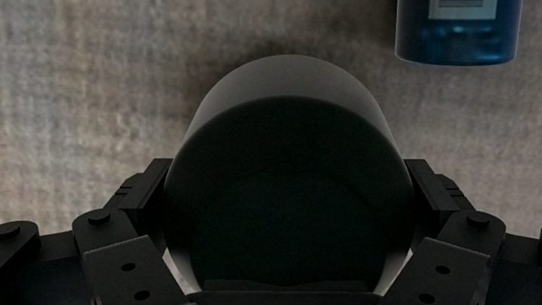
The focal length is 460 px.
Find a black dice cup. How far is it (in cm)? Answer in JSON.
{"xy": [331, 163], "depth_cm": 10.7}
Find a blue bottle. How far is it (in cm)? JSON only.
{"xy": [459, 18], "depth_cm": 14.5}
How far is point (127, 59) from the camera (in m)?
0.19
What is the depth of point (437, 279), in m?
0.08
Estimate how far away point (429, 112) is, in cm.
19.4
